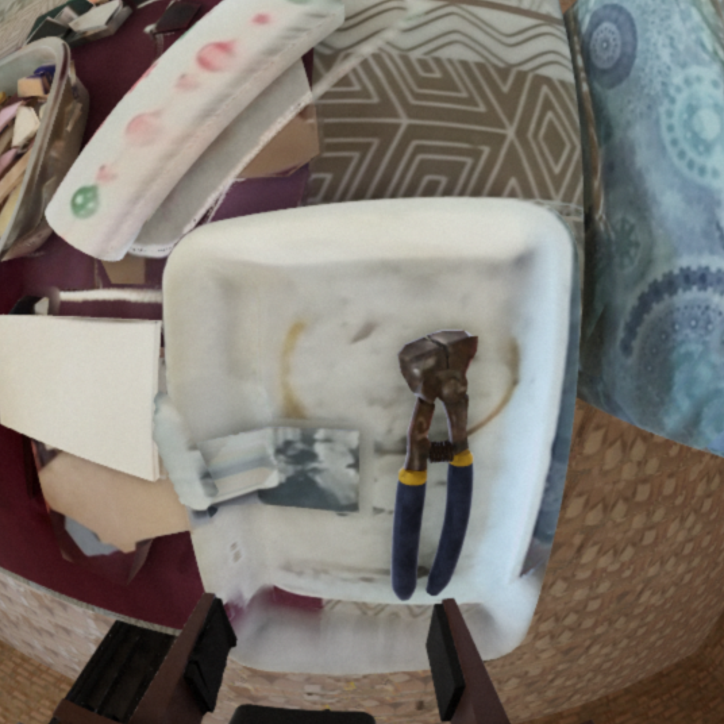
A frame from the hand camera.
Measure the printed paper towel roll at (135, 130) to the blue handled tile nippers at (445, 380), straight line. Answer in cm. It comes to 22.7 centimeters.
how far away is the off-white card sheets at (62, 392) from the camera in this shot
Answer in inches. 7.6 inches or so.
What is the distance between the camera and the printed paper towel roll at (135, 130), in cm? The depth is 14.7 centimeters.
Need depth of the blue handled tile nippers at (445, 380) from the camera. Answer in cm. Approximately 21.4 centimeters.
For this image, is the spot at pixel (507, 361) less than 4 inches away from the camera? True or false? False.
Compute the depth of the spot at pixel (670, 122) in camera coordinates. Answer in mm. Close to 148 millimeters.
